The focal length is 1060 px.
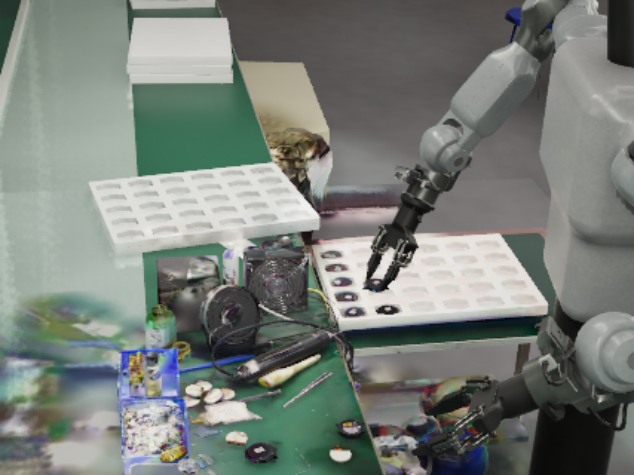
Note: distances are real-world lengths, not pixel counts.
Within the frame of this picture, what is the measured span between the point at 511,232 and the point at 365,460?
119.7cm

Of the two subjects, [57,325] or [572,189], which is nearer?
[572,189]

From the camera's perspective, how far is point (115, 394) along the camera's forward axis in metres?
1.835

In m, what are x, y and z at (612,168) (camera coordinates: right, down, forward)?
(0.380, -0.089, 1.361)

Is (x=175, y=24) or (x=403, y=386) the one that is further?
(x=175, y=24)

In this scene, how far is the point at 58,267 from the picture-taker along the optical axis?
2.229 m

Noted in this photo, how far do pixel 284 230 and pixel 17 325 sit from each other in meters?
0.655

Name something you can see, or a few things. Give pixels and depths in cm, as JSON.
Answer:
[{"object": "blue parts bin", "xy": [175, 453], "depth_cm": 161.2}, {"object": "white tray", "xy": [469, 294], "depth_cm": 234.3}, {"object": "dispenser bottle", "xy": [165, 333], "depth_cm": 192.2}, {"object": "black electric screwdriver", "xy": [287, 355], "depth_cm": 191.1}]

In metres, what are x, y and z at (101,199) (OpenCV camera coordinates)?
(-0.504, -0.089, 2.482)

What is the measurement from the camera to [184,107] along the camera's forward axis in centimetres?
312.4

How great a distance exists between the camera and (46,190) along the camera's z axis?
257.0 cm

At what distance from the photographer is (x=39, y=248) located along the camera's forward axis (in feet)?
7.554

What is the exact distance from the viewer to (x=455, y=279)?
2402mm

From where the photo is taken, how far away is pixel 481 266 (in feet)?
8.071

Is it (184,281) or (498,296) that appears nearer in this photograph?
(184,281)

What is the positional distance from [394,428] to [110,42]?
1.824m

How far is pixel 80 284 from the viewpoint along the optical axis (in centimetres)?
217.1

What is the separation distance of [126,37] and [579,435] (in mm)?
2507
